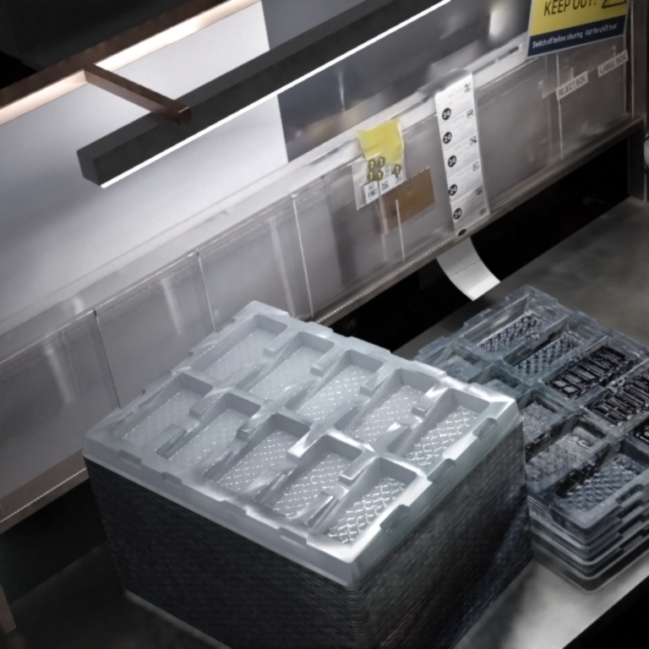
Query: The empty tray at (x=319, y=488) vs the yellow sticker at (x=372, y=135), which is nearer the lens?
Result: empty tray
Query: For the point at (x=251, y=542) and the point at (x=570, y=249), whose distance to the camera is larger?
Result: point at (x=570, y=249)
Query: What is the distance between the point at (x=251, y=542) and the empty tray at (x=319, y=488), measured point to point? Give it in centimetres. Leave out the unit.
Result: 13
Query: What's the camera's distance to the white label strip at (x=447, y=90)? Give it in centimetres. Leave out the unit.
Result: 264
